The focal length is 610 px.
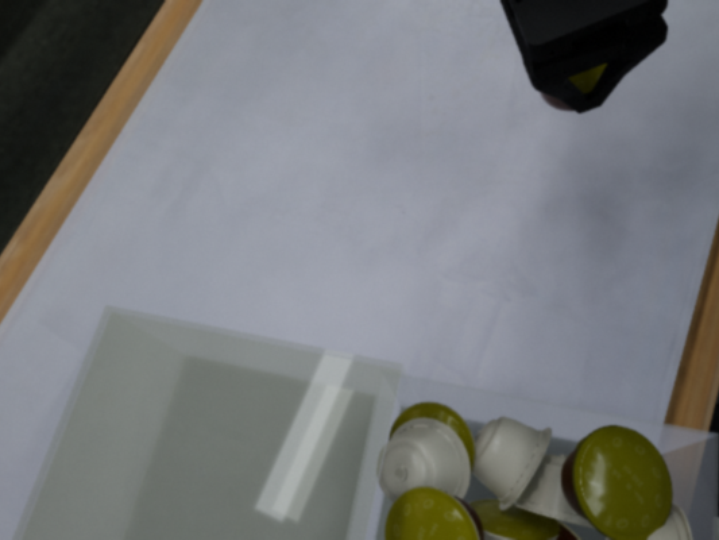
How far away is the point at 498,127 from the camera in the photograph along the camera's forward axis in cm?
49.6

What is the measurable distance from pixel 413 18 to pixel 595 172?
222 millimetres

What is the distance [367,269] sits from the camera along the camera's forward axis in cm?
46.8

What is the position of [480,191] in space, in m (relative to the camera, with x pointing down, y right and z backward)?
(-0.062, 0.095, -0.476)

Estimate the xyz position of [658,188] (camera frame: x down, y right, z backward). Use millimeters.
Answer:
(-60, 221, -452)

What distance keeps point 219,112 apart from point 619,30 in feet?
1.173

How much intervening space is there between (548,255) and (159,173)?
0.337 metres

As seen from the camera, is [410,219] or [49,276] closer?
[410,219]

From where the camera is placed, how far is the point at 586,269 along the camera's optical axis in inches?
17.24

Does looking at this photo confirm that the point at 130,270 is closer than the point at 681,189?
No

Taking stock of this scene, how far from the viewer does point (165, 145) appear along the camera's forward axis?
21.66 inches

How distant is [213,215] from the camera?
1.679 ft

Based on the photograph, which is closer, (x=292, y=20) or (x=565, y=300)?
(x=565, y=300)

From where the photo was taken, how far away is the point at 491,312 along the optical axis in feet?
1.437

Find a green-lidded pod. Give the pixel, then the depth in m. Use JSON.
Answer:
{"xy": [618, 459], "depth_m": 0.309}

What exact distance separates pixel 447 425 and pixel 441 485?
1.45 inches

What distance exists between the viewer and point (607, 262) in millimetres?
437

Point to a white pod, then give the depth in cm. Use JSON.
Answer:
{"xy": [501, 447], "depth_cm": 34.9}

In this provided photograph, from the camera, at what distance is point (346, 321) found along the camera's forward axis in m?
0.455
